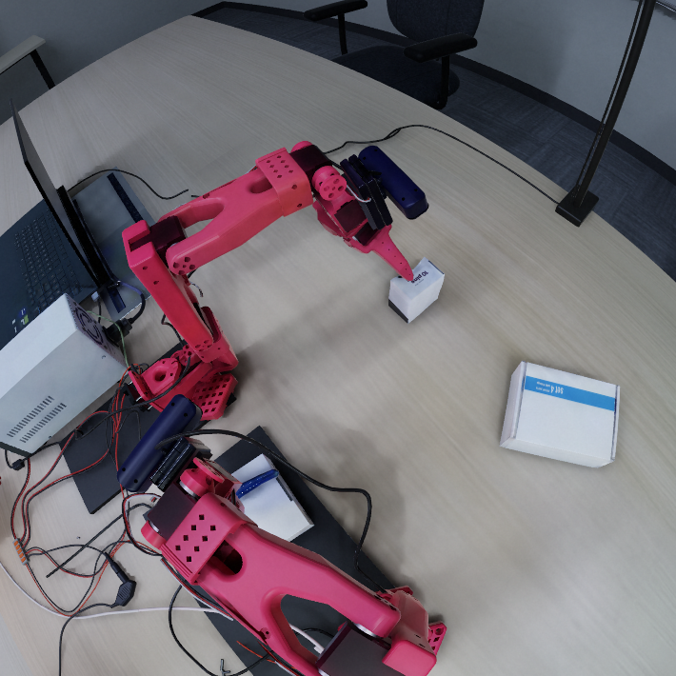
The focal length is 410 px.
the spot at 271,303 camera distance - 566 mm
the blue striped box at pixel 578,425 depth (from camera) - 401 mm
the small box at pixel 410,296 depth (from camera) - 478 mm
sensor-to-power supply at pixel 20,377 distance - 392 mm
the spot at 33,360 camera distance - 401 mm
depth of the spot at 279,347 - 533 mm
less depth (the spot at 370,144 vs the spot at 387,366) - The spot at 387,366
the spot at 256,362 camera depth - 526 mm
